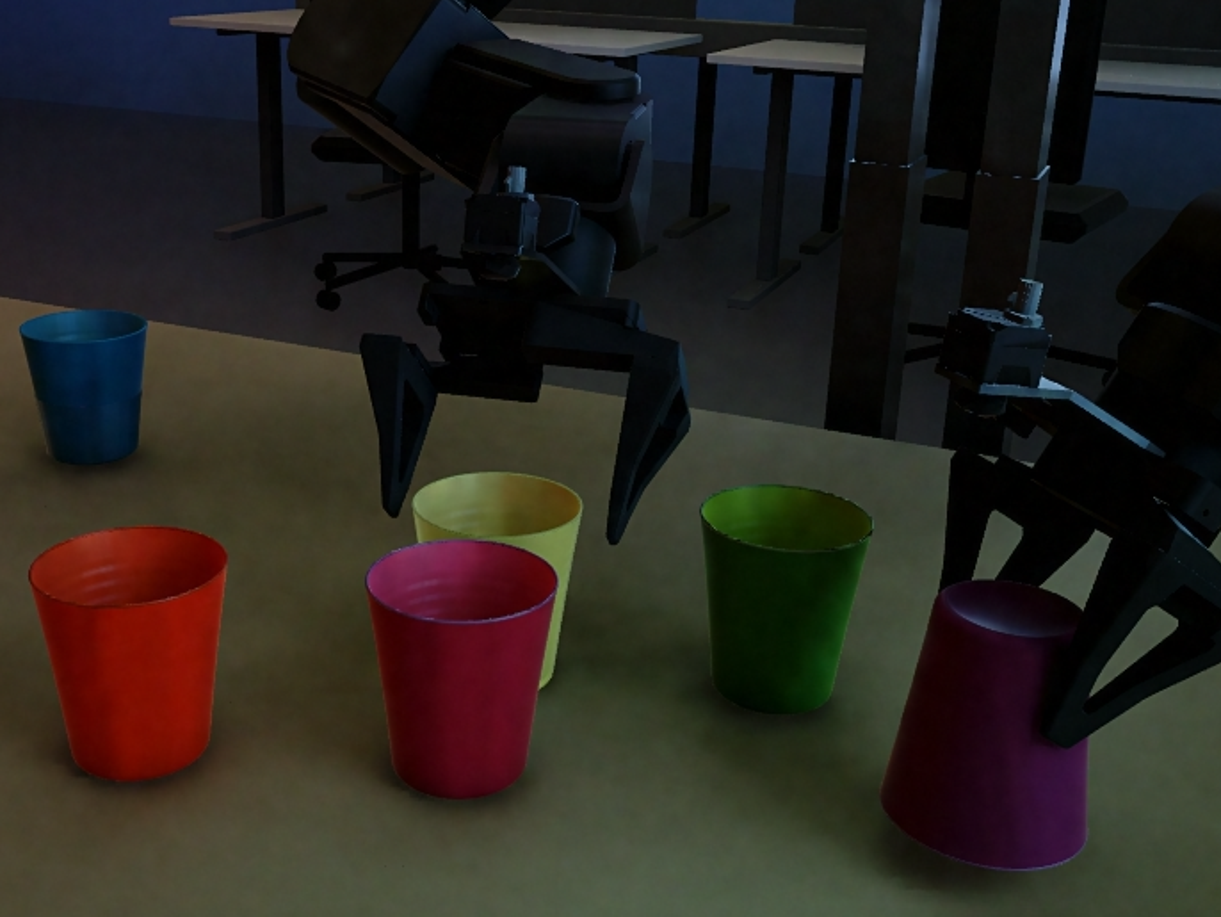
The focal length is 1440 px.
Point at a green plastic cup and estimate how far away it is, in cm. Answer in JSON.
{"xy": [759, 618], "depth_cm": 62.5}
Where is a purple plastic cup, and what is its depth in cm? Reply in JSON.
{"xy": [983, 684], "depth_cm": 50.5}
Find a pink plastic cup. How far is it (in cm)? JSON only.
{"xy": [461, 706], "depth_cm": 55.3}
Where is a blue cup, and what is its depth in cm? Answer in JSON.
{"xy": [80, 369], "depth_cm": 87.6}
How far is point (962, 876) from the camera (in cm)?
53.9
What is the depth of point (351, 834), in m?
0.55
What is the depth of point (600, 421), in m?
1.02
